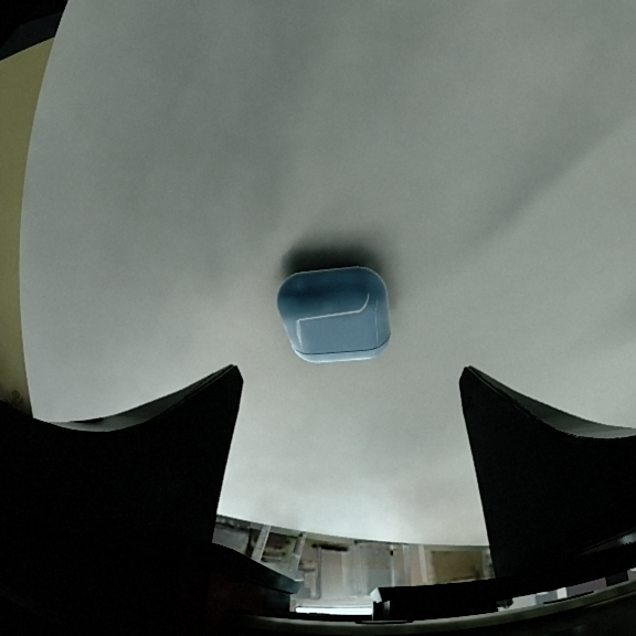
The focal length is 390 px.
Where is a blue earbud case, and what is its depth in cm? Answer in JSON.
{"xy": [335, 296], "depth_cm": 14.7}
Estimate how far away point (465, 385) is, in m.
0.144
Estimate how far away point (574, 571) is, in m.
0.064
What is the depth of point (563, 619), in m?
0.027
